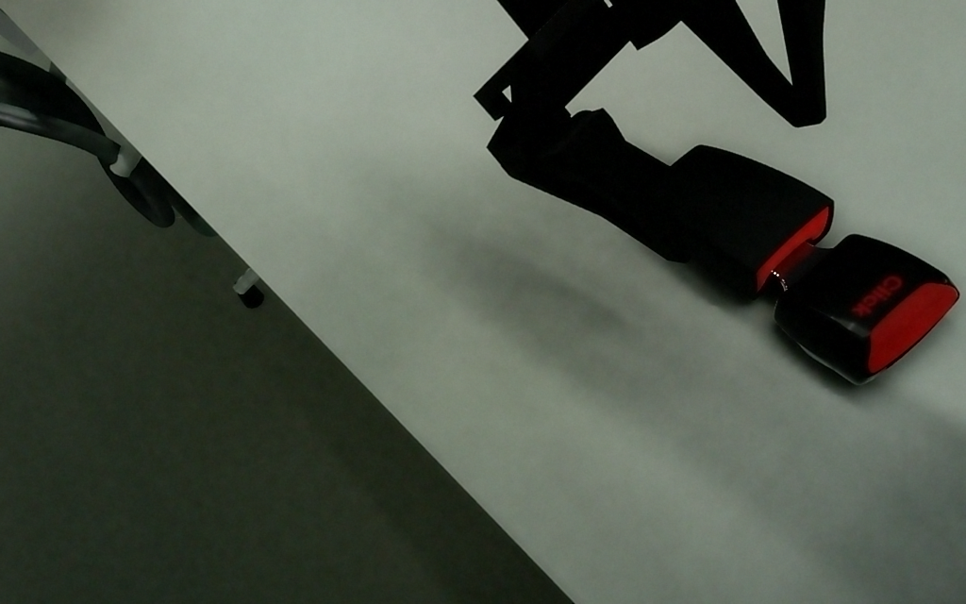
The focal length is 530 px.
the black buckle extender @ (880, 310) real width (centimeters):
6
